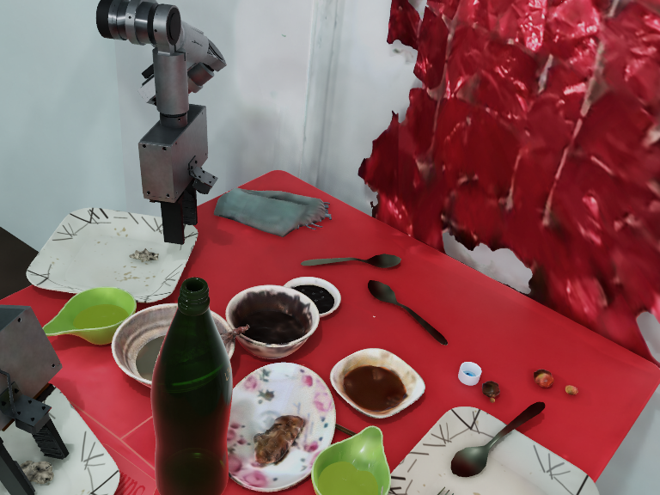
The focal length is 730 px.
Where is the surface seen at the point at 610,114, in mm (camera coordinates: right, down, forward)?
(372, -176, 954)

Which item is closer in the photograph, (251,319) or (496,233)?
(251,319)

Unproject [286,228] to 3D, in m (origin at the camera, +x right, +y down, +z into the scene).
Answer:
(-0.073, -0.033, 1.243)

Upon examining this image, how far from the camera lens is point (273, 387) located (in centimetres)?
96.0

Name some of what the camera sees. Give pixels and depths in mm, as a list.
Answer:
- green soda bottle (204, 418): 716 mm
- green container (92, 310): 1016 mm
- grey cloth (250, 203): 1285 mm
- white dish (388, 379): 984 mm

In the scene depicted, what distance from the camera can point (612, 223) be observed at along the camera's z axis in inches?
40.03

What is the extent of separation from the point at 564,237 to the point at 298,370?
443 millimetres

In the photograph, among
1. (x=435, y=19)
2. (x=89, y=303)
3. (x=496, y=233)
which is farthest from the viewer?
(x=496, y=233)

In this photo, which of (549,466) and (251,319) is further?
(251,319)

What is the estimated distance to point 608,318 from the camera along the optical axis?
1103 millimetres

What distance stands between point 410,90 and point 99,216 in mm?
538

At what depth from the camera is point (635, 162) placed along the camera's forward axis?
3.160ft

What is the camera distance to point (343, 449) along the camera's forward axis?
85.0 cm

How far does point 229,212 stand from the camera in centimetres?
126.2

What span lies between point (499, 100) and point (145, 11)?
19.46 inches

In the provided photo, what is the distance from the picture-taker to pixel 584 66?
94.8cm

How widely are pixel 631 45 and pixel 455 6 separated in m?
0.260

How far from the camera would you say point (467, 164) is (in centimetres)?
113.8
